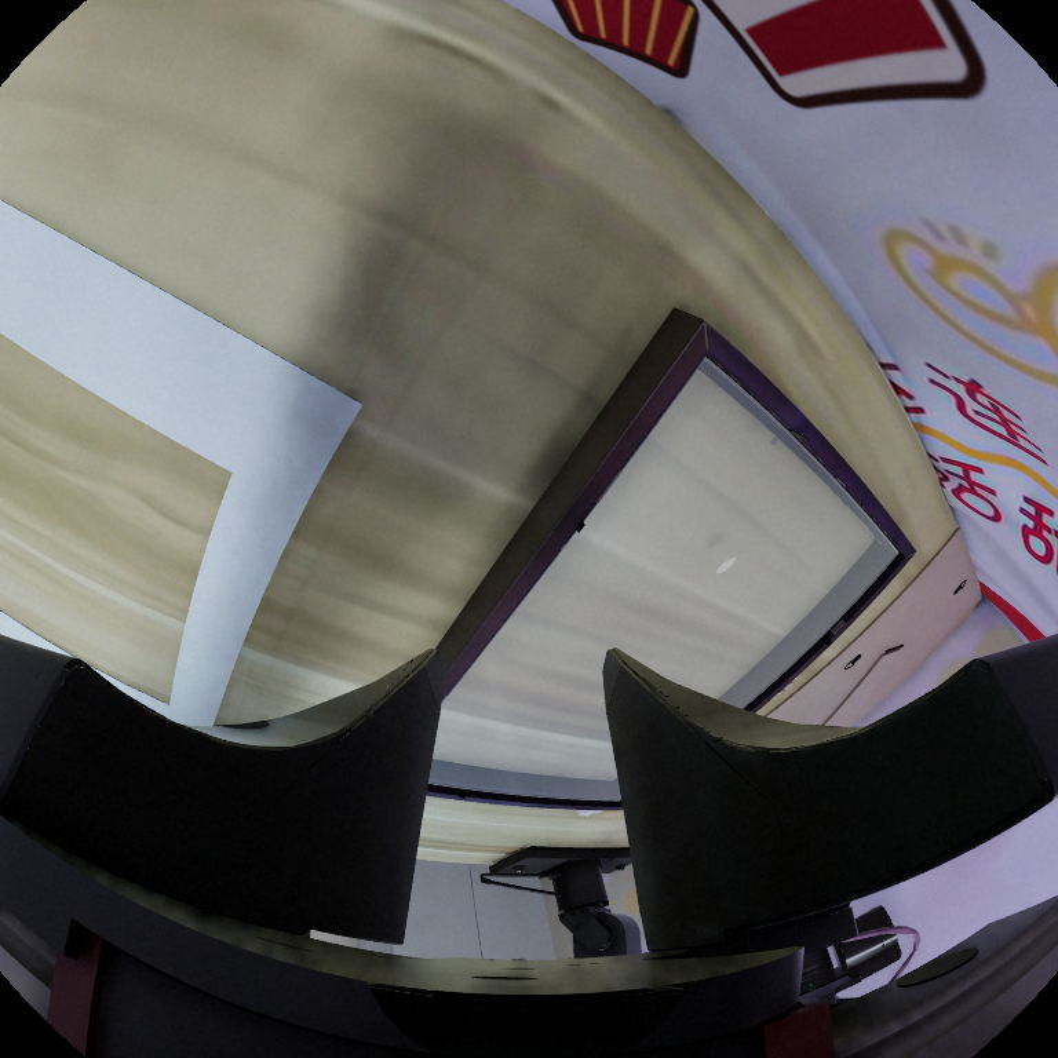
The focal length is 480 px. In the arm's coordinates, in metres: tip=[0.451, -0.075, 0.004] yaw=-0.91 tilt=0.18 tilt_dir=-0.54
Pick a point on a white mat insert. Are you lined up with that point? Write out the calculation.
White mat insert: pixel (256, 391)
Spot straight below the gripper: (491, 496)
Error right in the picture ~ -0.082 m
Error up in the picture ~ 0.055 m
Picture right, in the arm's axes = (cos(yaw), sin(yaw)) = (cos(-0.91), sin(-0.91)) = (0.614, -0.790)
Picture up, in the arm's axes = (-sin(yaw), cos(yaw)) = (0.790, 0.614)
Move = error right * picture right + error up * picture up = -0.082 * (0.614, -0.790) + 0.055 * (0.790, 0.614) = (-0.007, 0.099) m
Target = tip + move = (0.451, -0.075) + (-0.007, 0.099) = (0.444, 0.024) m
Distance to move = sqrt((-0.007)**2 + 0.099**2) = 0.099 m
Lined up (within 0.02 m)? 0.099 >= 0.02, so no
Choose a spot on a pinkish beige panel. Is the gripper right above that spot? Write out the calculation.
Pinkish beige panel: pixel (937, 587)
Spot straight below the gripper: (491, 496)
Error right in the picture ~ 0.377 m
Error up in the picture ~ -0.122 m
Picture right, in the arm's axes = (cos(yaw), sin(yaw)) = (cos(-0.91), sin(-0.91)) = (0.614, -0.790)
Picture up, in the arm's axes = (-sin(yaw), cos(yaw)) = (0.790, 0.614)
Move = error right * picture right + error up * picture up = 0.377 * (0.614, -0.790) + (-0.122) * (0.790, 0.614) = (0.135, -0.373) m
Target = tip + move = (0.451, -0.075) + (0.135, -0.373) = (0.586, -0.448) m
Distance to move = sqrt(0.135**2 + (-0.373)**2) = 0.397 m
Lined up (within 0.02 m)? 0.397 >= 0.02, so no
